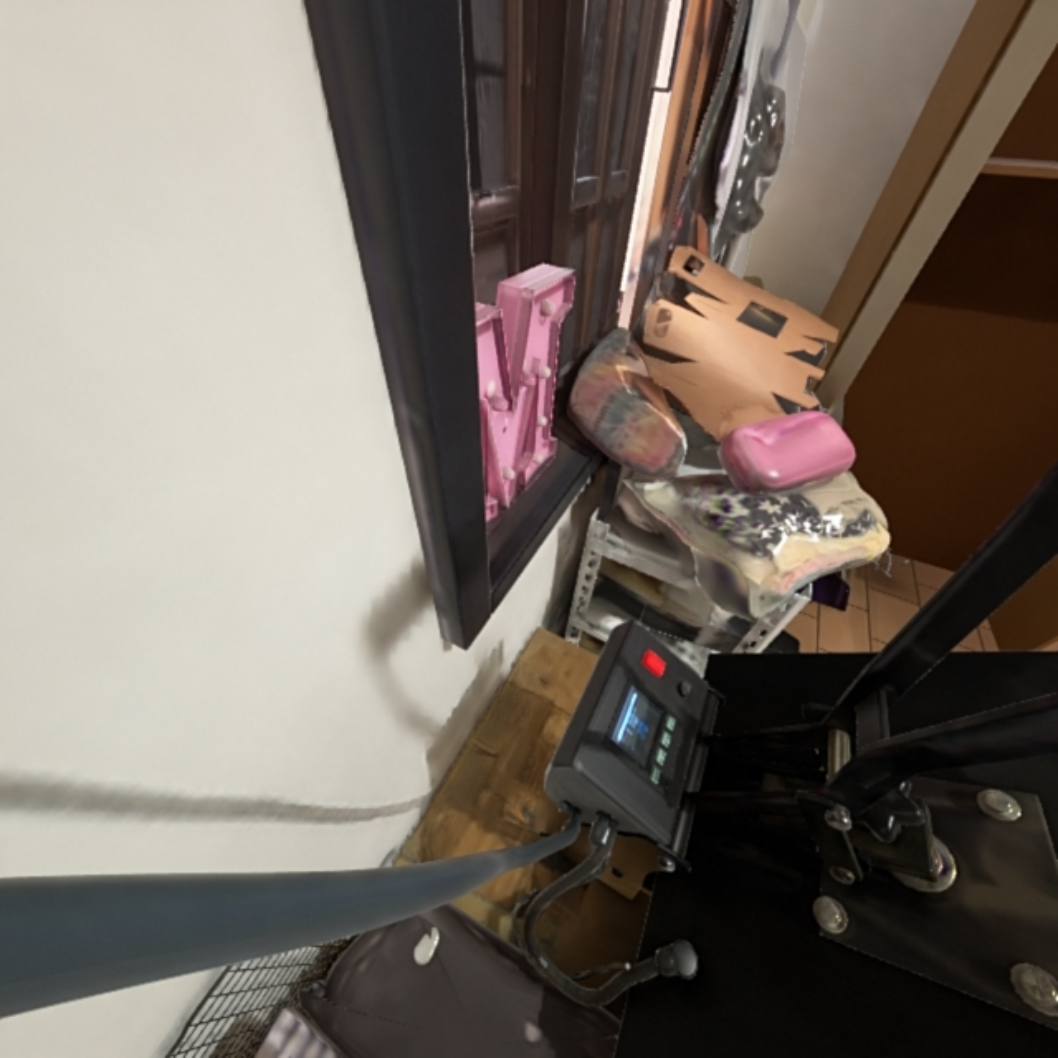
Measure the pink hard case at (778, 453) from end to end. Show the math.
Physical size ~ 15.4 cm
Opposite edges: (722, 467), (847, 438)
Size in the image = sqrt((847 - 722)**2 + (467 - 438)**2) = 128 px
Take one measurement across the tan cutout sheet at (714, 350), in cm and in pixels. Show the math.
Physical size ~ 27.1 cm
Opposite edges: (646, 313), (816, 405)
Size in the image = sqrt((816 - 646)**2 + (405 - 313)**2) = 193 px
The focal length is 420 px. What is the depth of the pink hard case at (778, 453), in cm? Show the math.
Distance from the camera = focal length * physical size / size in the image = 420 * 15.4 / 128 = 50.5 cm
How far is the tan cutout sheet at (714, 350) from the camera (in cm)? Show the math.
Distance from the camera = focal length * physical size / size in the image = 420 * 27.1 / 193 = 59.0 cm
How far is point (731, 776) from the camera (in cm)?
40.7
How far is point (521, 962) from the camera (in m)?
0.409
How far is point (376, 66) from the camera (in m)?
0.138
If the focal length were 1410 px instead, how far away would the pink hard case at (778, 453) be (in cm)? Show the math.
Distance from the camera = focal length * physical size / size in the image = 1410 * 15.4 / 128 = 169.6 cm
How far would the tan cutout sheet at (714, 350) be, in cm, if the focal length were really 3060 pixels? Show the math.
Distance from the camera = focal length * physical size / size in the image = 3060 * 27.1 / 193 = 429.7 cm
